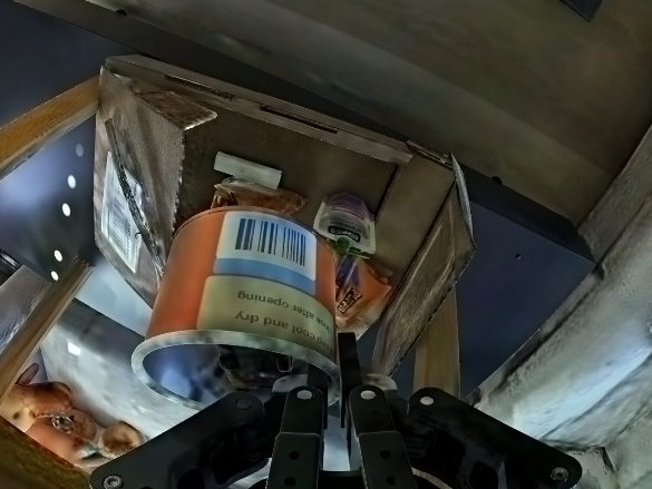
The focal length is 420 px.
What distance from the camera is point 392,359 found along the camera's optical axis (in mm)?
485

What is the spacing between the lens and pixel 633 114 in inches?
32.93

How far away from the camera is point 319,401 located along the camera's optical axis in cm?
12.5

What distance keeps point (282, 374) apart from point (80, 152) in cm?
61.5

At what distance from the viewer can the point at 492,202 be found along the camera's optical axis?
1.929ft

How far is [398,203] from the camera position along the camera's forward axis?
55.8 cm

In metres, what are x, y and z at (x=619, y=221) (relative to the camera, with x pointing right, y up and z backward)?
(0.715, 0.028, -0.847)

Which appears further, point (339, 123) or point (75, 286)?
point (75, 286)

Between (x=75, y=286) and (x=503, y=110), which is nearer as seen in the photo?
(x=75, y=286)

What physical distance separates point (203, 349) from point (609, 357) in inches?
35.24

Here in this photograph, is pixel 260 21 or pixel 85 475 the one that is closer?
pixel 85 475

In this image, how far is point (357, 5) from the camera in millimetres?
810

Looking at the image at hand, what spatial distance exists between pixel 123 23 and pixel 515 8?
2.651 feet

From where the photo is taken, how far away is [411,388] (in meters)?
0.813

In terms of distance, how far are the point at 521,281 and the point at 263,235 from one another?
580 mm

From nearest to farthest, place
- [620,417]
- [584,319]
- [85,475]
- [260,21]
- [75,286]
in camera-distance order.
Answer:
[85,475] < [75,286] < [584,319] < [260,21] < [620,417]

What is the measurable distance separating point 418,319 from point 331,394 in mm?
303

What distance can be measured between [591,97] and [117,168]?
1018 millimetres

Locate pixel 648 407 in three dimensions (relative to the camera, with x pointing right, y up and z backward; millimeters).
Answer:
(974, -548, -959)

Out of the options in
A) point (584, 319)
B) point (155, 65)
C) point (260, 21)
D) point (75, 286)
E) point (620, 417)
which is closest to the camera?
point (155, 65)

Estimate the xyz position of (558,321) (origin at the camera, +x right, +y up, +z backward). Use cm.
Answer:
(53.1, -19.4, -85.4)

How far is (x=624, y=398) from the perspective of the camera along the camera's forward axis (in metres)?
0.929

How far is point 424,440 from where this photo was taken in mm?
122
